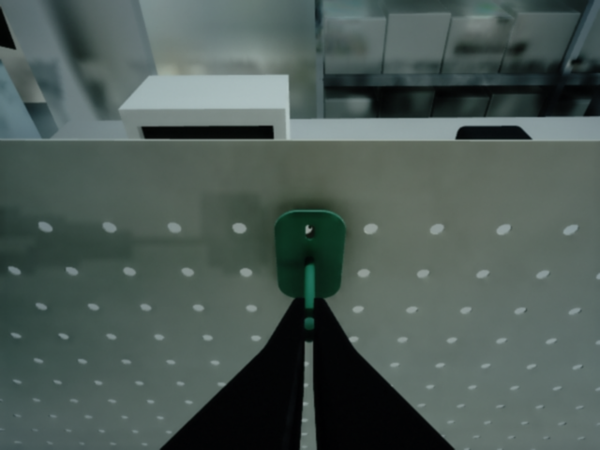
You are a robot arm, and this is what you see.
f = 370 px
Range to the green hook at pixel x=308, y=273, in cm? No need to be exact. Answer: The green hook at pixel x=308, y=273 sits about 13 cm away.
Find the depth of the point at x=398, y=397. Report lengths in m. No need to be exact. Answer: Approximately 0.06 m.
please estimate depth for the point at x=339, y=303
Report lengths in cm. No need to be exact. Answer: I'd say 18 cm.
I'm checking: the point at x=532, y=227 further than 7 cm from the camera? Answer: Yes
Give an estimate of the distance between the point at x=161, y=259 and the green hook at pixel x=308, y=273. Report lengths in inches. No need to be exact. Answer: Straight line: 3 in.
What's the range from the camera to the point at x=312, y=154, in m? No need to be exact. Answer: The point at x=312, y=154 sits about 0.12 m away.
